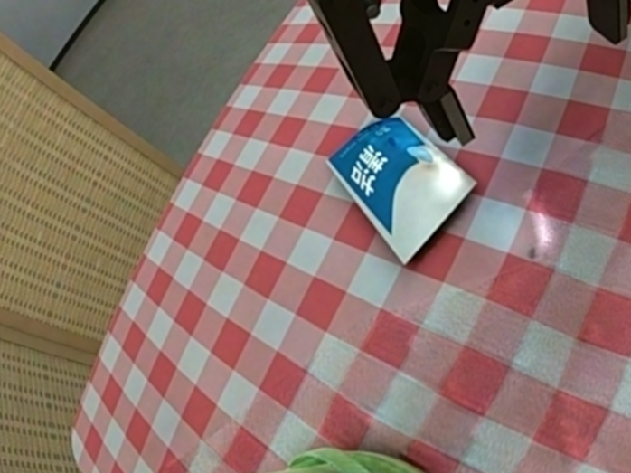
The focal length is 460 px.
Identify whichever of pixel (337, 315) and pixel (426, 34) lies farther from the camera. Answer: pixel (337, 315)
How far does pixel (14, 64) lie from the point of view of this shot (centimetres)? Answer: approximately 75.6 cm
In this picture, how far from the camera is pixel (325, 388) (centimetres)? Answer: approximately 28.4 cm
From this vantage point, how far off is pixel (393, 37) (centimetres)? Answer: approximately 38.4 cm
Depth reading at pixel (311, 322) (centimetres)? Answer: approximately 31.0 cm
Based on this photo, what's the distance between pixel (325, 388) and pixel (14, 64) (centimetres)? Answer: approximately 89.7 cm
